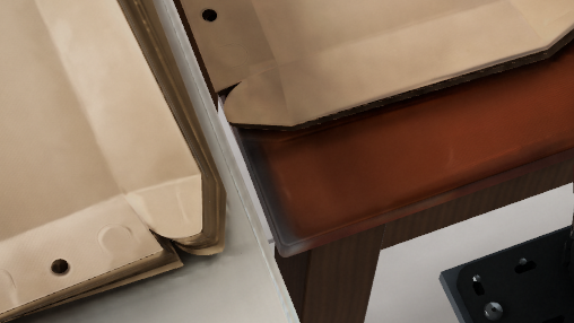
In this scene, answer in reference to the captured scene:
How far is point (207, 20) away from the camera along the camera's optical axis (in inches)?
40.91

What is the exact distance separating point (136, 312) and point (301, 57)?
0.760 feet

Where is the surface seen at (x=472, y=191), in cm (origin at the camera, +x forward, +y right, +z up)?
(101.2, 13.0, -2.1)

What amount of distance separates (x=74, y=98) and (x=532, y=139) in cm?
31.9

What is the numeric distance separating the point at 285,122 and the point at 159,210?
127 mm

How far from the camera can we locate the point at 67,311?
90.0 cm

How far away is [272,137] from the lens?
1.008m

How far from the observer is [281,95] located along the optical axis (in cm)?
100.7

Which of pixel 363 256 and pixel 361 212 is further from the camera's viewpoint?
pixel 363 256

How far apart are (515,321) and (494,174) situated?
0.399 feet

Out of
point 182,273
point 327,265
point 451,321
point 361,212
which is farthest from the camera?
point 451,321

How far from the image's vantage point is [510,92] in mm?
1031

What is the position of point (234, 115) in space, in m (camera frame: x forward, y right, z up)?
(0.997, -0.036, 0.031)

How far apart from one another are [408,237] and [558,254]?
0.169 m

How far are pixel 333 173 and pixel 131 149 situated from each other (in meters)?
0.147

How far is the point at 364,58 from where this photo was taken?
1.024 metres

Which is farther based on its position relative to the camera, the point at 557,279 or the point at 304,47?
the point at 304,47

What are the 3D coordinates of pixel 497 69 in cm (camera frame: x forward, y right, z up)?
(103.3, 15.0, 6.6)

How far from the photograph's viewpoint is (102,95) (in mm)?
951

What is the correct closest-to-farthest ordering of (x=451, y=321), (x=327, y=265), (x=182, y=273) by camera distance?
1. (x=182, y=273)
2. (x=327, y=265)
3. (x=451, y=321)

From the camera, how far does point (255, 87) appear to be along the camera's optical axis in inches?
39.74

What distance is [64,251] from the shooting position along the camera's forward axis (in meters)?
0.899

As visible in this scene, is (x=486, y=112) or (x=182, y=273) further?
(x=486, y=112)
